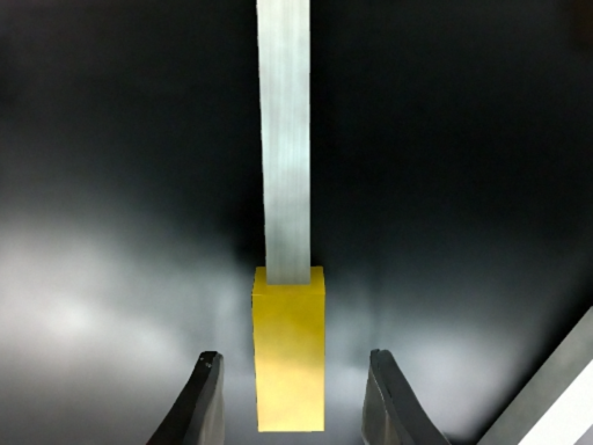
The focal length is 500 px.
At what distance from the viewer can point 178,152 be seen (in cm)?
12.6

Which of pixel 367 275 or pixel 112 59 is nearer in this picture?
pixel 112 59

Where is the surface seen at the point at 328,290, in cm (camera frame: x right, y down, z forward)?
(0.9, 1.9, 14.0)

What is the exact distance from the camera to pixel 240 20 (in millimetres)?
114

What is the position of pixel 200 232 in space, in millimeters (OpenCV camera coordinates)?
(-25, 3, 134)

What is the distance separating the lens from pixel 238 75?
0.119m

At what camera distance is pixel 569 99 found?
0.394 feet

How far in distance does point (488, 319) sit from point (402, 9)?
87 mm

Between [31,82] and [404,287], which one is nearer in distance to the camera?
[31,82]

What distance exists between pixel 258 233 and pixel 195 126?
32 mm

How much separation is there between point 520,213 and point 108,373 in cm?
12.6

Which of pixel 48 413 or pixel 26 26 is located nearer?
pixel 26 26

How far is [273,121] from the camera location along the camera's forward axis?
0.112 metres

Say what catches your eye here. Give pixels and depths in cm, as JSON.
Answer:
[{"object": "long rod", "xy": [287, 270], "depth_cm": 12.5}]

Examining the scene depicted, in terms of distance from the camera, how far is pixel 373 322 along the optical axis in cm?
14.4

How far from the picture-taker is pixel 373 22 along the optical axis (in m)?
0.114

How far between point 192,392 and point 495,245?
8.6 centimetres

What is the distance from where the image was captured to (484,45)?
0.380 feet
